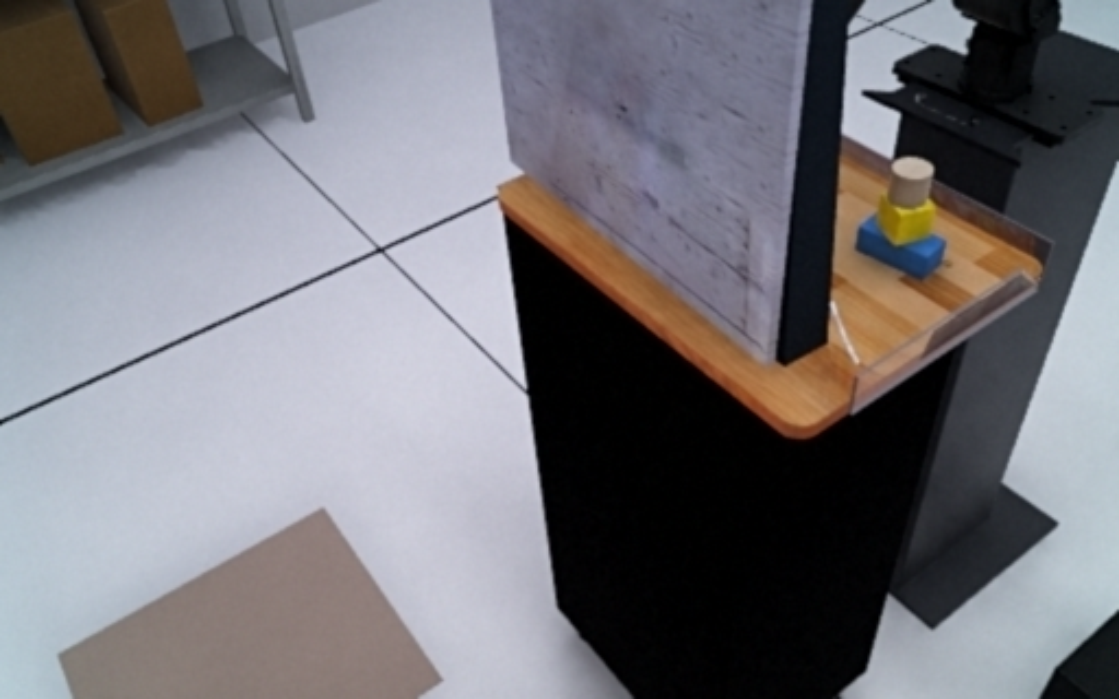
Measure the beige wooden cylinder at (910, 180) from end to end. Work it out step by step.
Actual size ≈ 4.2 cm
Opposite edges: (904, 209), (915, 157)
Size in the image = √((915 − 904)² + (209 − 157)²) = 53 px
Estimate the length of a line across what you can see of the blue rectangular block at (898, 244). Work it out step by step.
Actual size ≈ 7.2 cm
Opposite edges: (859, 226), (941, 264)
Size in the image = √((941 − 859)² + (264 − 226)²) = 90 px
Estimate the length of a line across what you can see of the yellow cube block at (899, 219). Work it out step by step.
Actual size ≈ 4.4 cm
Opposite edges: (876, 216), (932, 224)
Size in the image = √((932 − 876)² + (224 − 216)²) = 57 px
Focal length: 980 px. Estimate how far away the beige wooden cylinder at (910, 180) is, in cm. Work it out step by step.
Depth = focal length × actual size ÷ size in the image = 980 × 4.2 ÷ 53 = 77.7 cm
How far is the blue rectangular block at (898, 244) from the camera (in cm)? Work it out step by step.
Depth = focal length × actual size ÷ size in the image = 980 × 7.2 ÷ 90 = 78.4 cm
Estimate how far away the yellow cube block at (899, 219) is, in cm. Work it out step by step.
Depth = focal length × actual size ÷ size in the image = 980 × 4.4 ÷ 57 = 75.6 cm
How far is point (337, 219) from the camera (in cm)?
225.1
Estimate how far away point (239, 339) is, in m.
1.963
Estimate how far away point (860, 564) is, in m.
1.058
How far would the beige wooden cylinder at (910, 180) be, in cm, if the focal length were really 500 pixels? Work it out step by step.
Depth = focal length × actual size ÷ size in the image = 500 × 4.2 ÷ 53 = 39.6 cm
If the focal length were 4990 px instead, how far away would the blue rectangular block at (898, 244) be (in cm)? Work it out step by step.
Depth = focal length × actual size ÷ size in the image = 4990 × 7.2 ÷ 90 = 399.2 cm
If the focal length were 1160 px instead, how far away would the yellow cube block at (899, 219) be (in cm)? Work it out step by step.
Depth = focal length × actual size ÷ size in the image = 1160 × 4.4 ÷ 57 = 89.5 cm
